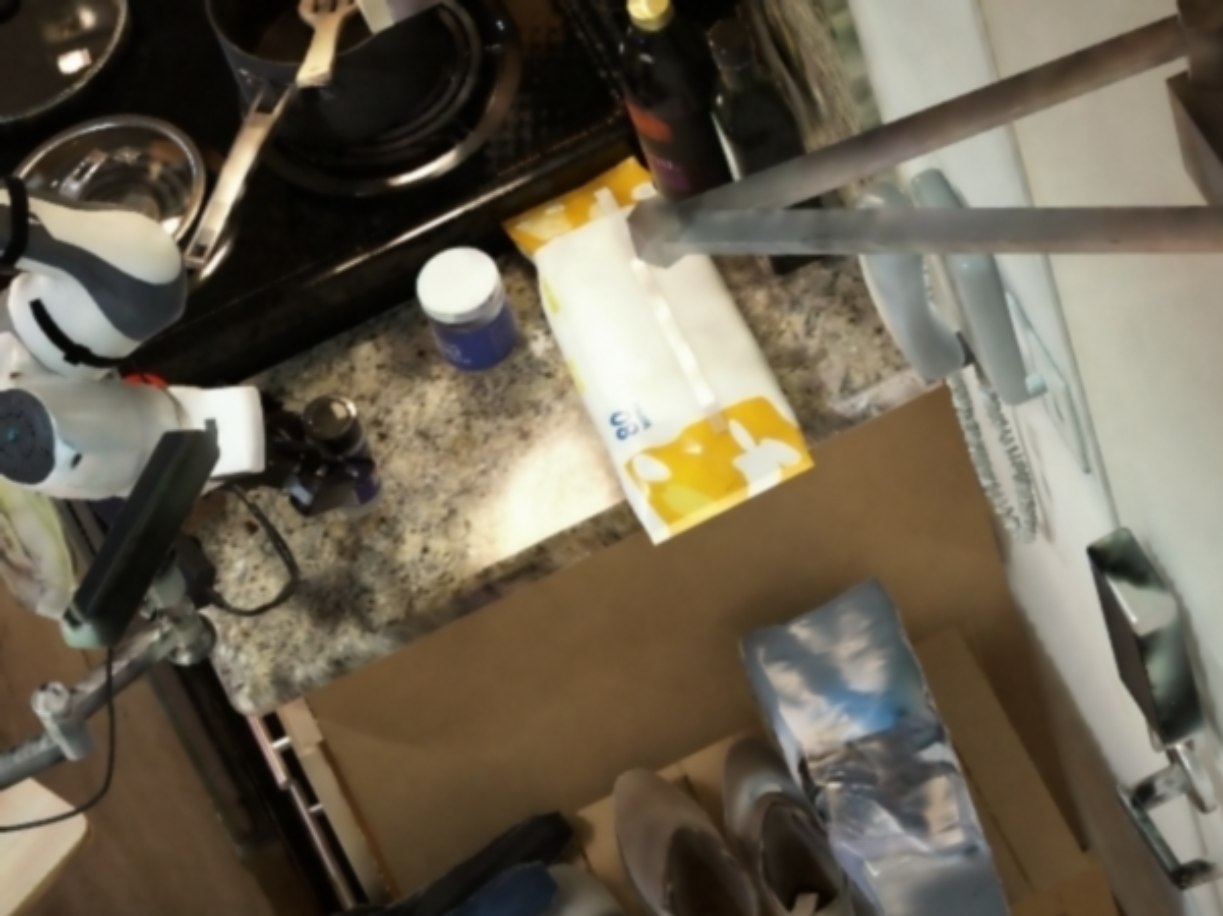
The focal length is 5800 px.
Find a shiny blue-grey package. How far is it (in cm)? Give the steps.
Pixel: (896, 819)
Opposite edges: (811, 808), (951, 750)
Span in pixels = sqrt((951 - 811)**2 + (808 - 750)**2) = 152 px
Actual span ~ 12.1 cm
Distance from the camera = focal length * actual span / span in pixels = 5800 * 12.1 / 152 = 461.7 cm
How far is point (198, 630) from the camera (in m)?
4.197
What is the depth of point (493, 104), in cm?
467.4
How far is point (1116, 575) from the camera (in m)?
3.983
